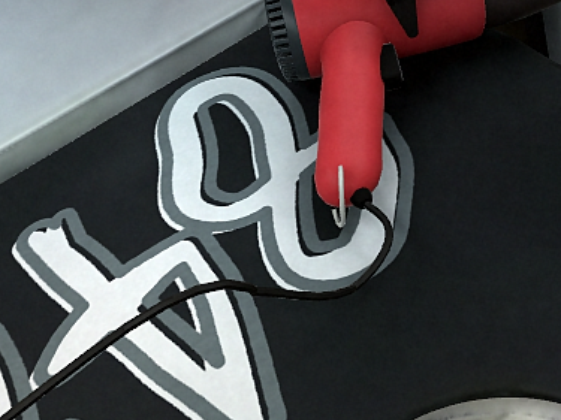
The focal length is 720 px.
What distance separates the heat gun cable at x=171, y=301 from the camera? 32.2 cm
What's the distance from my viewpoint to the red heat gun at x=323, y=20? 47.7 cm
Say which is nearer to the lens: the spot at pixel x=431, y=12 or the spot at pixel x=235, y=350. The spot at pixel x=235, y=350
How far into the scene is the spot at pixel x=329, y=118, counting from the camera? 44.2 cm
